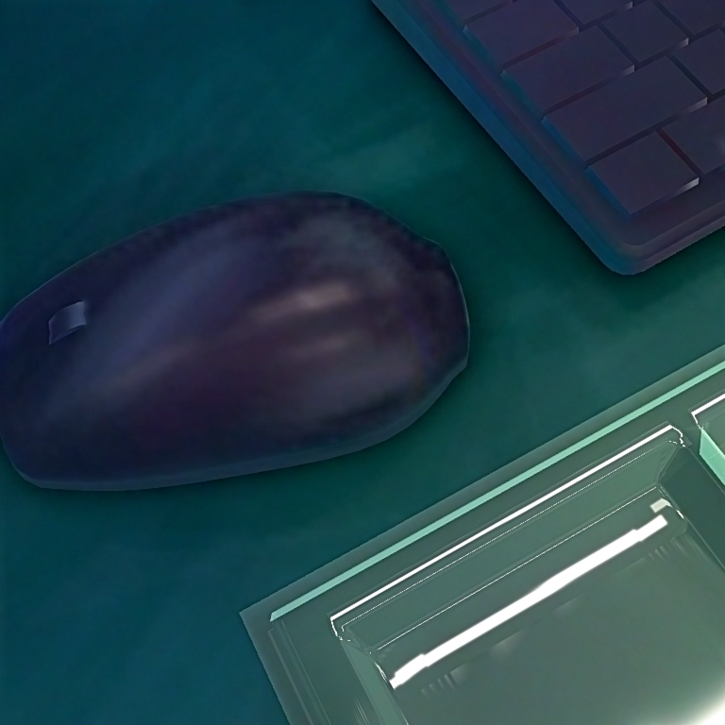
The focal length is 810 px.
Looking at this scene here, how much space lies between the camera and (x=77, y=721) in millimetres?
166

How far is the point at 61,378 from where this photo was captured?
173 millimetres

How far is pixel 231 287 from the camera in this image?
0.165 m

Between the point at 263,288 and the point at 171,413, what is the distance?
0.033 metres

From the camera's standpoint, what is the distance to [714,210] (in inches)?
8.01

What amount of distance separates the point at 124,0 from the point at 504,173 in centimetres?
14.3

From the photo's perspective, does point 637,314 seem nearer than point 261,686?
No

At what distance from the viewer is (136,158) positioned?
9.26 inches

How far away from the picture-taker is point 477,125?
234 millimetres

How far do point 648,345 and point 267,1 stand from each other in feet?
0.544

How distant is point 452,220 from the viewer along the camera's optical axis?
0.219m

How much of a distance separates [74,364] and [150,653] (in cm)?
6.3

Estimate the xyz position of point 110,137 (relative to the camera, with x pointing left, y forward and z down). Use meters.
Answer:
(0.075, 0.240, -0.067)

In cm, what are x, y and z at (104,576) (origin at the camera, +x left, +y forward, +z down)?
(5.7, 17.9, 4.8)

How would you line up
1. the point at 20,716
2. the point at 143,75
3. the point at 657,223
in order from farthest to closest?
the point at 143,75 > the point at 657,223 > the point at 20,716

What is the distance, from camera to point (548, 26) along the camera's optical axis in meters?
0.226

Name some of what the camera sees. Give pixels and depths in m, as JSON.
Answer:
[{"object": "black mouse", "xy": [211, 320], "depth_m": 0.164}]

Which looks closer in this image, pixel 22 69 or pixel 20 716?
pixel 20 716
